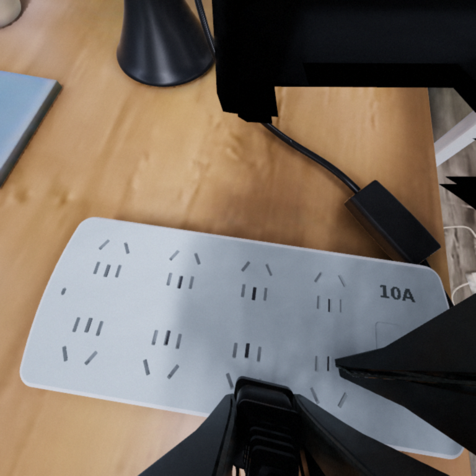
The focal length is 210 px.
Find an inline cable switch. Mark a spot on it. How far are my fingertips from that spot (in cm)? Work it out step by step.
Where the fingertips would meet: pixel (262, 413), depth ~ 8.0 cm
Inline cable switch: pixel (397, 222), depth ~ 14.5 cm
Forward = object depth - fingertip depth = 14.5 - 8.0 = 6.5 cm
Right of the fingertips ~ 10.1 cm
Down from the fingertips ~ -7.7 cm
Distance = sqrt(forward**2 + right**2 + down**2) = sqrt(6.5**2 + 10.1**2 + (-7.7)**2) = 14.3 cm
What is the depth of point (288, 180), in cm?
17.6
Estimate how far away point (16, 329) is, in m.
0.14
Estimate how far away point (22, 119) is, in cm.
18.0
